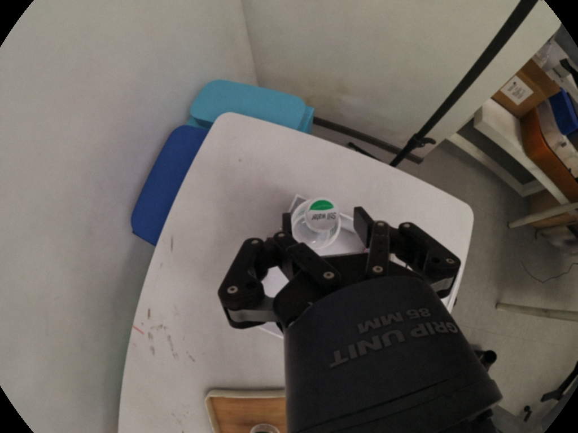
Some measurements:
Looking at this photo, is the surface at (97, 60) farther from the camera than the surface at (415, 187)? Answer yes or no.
no

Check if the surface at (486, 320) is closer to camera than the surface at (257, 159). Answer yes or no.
no

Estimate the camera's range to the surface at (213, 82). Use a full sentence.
From the lens, the surface at (213, 82) is about 51.0 centimetres away.

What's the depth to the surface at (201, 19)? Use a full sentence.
The image puts the surface at (201, 19) at a depth of 38.1 centimetres.

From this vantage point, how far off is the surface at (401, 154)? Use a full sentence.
The range from the camera to the surface at (401, 154) is 54.6 centimetres.

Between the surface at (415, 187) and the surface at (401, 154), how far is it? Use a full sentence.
The direct distance between the surface at (401, 154) and the surface at (415, 187) works out to 18.3 centimetres.

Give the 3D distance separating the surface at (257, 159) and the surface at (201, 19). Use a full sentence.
Measured in 3D, the distance from the surface at (257, 159) to the surface at (201, 19) is 39.7 centimetres.

